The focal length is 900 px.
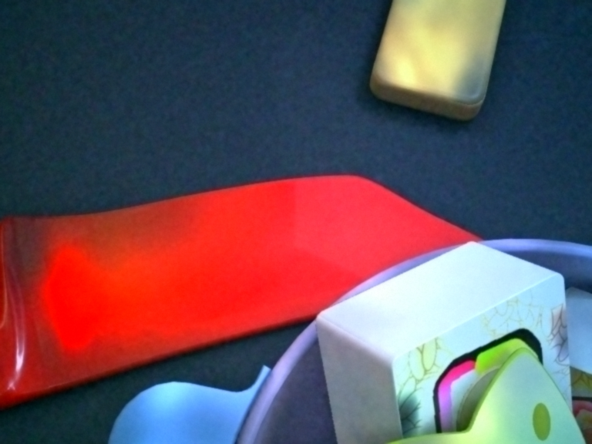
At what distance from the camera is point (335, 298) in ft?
0.725

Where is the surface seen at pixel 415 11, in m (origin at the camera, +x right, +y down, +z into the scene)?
(0.034, -0.059, 0.254)

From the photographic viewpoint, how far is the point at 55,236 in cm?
22.4

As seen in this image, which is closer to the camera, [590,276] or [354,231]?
[590,276]

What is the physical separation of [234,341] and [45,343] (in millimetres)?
44

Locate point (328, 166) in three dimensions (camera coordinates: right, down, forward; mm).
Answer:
(9, -15, 242)

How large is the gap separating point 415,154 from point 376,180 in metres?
0.014

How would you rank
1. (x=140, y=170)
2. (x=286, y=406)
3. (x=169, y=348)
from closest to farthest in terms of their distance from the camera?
1. (x=286, y=406)
2. (x=169, y=348)
3. (x=140, y=170)

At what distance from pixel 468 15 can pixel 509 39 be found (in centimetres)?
1.8

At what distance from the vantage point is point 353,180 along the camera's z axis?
9.35 inches

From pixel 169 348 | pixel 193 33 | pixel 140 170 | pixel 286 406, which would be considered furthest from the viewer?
pixel 193 33

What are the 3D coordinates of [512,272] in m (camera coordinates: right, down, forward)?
(0.037, 0.009, 0.154)

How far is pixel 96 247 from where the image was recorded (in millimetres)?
224

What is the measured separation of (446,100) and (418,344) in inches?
4.65

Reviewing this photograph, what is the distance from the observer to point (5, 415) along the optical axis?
207mm

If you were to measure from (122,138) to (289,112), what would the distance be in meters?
0.046

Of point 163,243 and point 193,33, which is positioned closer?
point 163,243

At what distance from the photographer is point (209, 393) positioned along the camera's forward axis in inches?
6.12

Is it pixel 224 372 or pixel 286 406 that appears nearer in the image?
pixel 286 406

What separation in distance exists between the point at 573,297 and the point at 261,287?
7.7 centimetres

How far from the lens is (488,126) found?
0.250 metres

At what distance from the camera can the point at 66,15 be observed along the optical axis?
10.20 inches

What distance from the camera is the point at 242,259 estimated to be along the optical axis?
0.737ft
